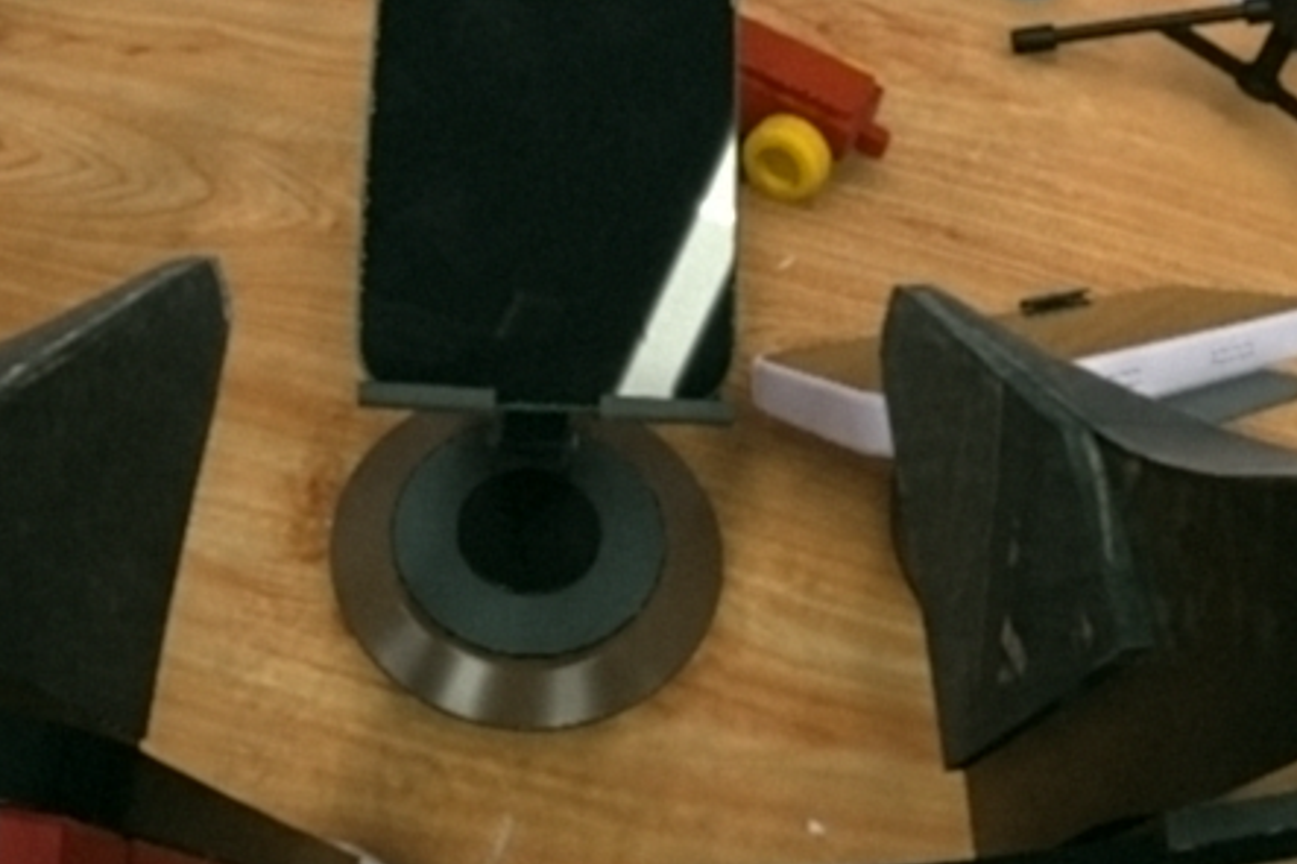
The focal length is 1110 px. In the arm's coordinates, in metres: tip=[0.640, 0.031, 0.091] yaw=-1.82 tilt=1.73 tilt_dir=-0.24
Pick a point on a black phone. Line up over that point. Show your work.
Black phone: pixel (551, 229)
Where the gripper would land: (508, 646)
Error right in the picture ≈ 0.002 m
Error up in the picture ≈ 0.045 m
Picture right, in the arm's axes = (cos(yaw), sin(yaw)) = (cos(-1.82), sin(-1.82)) = (-0.247, -0.969)
Picture up, in the arm's axes = (-sin(yaw), cos(yaw)) = (0.969, -0.247)
Move = error right × picture right + error up × picture up = 0.002 × (-0.247, -0.969) + 0.045 × (0.969, -0.247) = (0.043, -0.013) m
New position = tip + move = (0.640, 0.031) + (0.043, -0.013) = (0.683, 0.018) m
Distance to move = √(0.043² + (-0.013)²) = 0.045 m
Lined up already (within 0.02 m)? 0.045 ≥ 0.02, so no
